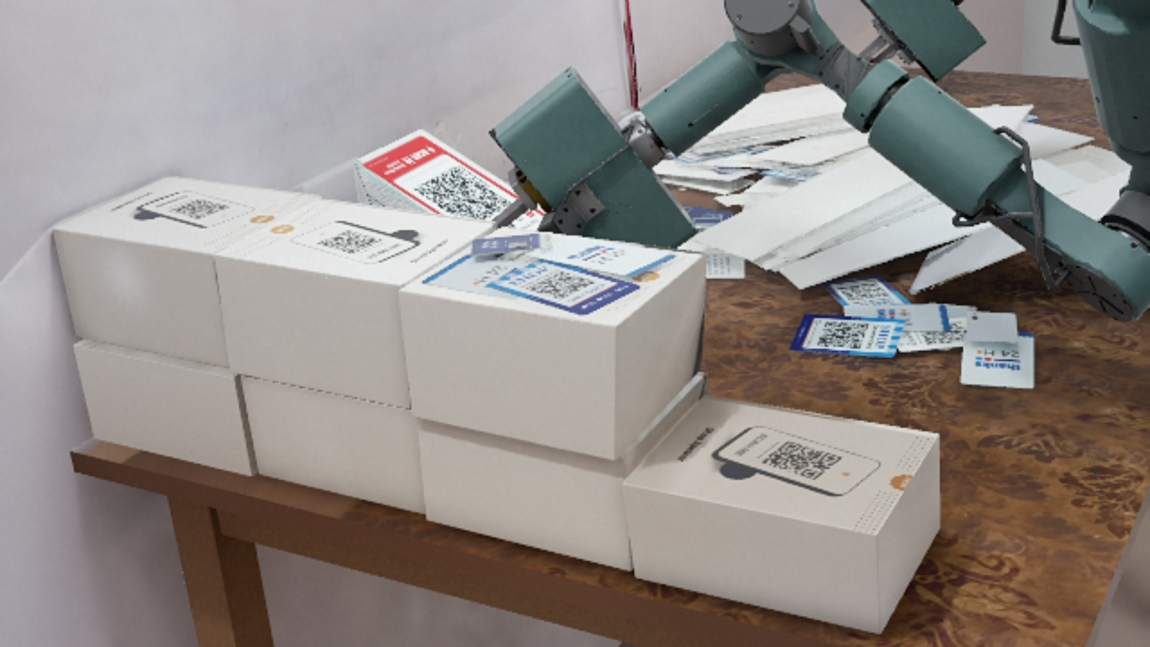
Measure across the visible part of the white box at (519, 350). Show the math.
Actual size ~ 19.9 cm
Edge pixels: (404, 350), (702, 350)
Size in pixels = 702 - 404 = 298 px
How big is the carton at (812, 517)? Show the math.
Actual size ~ 20.3 cm
Edge pixels: (623, 486), (934, 538)
Size in pixels = sqrt((934 - 623)**2 + (538 - 486)**2) = 315 px
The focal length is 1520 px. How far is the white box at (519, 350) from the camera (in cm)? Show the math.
Distance = focal length * actual size / size in pixels = 1520 * 19.9 / 298 = 101.5 cm
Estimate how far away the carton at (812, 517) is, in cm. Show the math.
Distance = focal length * actual size / size in pixels = 1520 * 20.3 / 315 = 98.0 cm
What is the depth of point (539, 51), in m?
1.74
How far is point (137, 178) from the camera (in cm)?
121.7
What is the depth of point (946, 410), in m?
1.15
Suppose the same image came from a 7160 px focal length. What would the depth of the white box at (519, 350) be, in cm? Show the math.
Distance = focal length * actual size / size in pixels = 7160 * 19.9 / 298 = 478.1 cm
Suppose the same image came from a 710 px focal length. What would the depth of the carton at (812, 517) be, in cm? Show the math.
Distance = focal length * actual size / size in pixels = 710 * 20.3 / 315 = 45.8 cm
